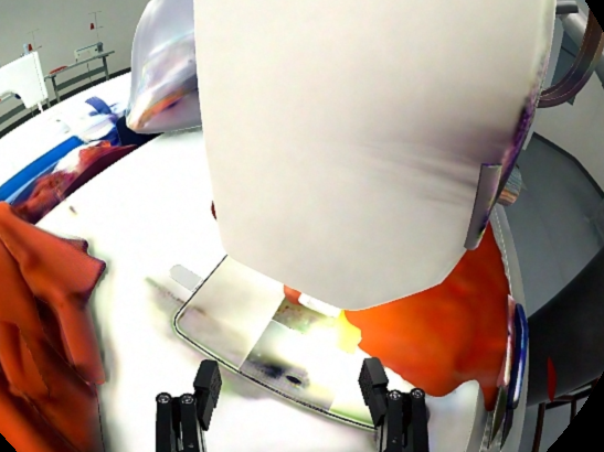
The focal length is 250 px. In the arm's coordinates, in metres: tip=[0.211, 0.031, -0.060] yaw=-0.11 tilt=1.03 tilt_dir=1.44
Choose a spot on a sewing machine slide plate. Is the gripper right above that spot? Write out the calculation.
Sewing machine slide plate: at (295, 377)
Going straight down, the gripper lands at: (286, 385)
Gap right in the picture ≈ 0.006 m
Gap up in the picture ≈ 0.005 m
Picture right, in the arm's axes = (cos(yaw), sin(yaw)) = (cos(-0.11), sin(-0.11)) = (0.994, -0.110)
Picture up, in the arm's axes = (-sin(yaw), cos(yaw)) = (0.110, 0.994)
Move = gap right × picture right + gap up × picture up = 0.006 × (0.994, -0.110) + 0.005 × (0.110, 0.994) = (0.007, 0.004) m
Target = tip + move = (0.211, 0.031) + (0.007, 0.004) = (0.218, 0.035) m
Length of the move = √(0.007² + 0.004²) = 0.008 m
Lined up (within 0.02 m)? 0.008 < 0.02, so yes
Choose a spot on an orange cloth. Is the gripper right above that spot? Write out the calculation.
Orange cloth: at (27, 259)
Going straight down, the gripper lands at: (286, 385)
Gap right in the picture ≈ -0.228 m
Gap up in the picture ≈ 0.046 m
Picture right, in the arm's axes = (cos(yaw), sin(yaw)) = (cos(-0.11), sin(-0.11)) = (0.994, -0.110)
Picture up, in the arm's axes = (-sin(yaw), cos(yaw)) = (0.110, 0.994)
Move = gap right × picture right + gap up × picture up = -0.228 × (0.994, -0.110) + 0.046 × (0.110, 0.994) = (-0.222, 0.071) m
Target = tip + move = (0.211, 0.031) + (-0.222, 0.071) = (-0.011, 0.102) m
Length of the move = √((-0.222)² + 0.071²) = 0.233 m
Lined up (within 0.02 m)? 0.233 ≥ 0.02, so no
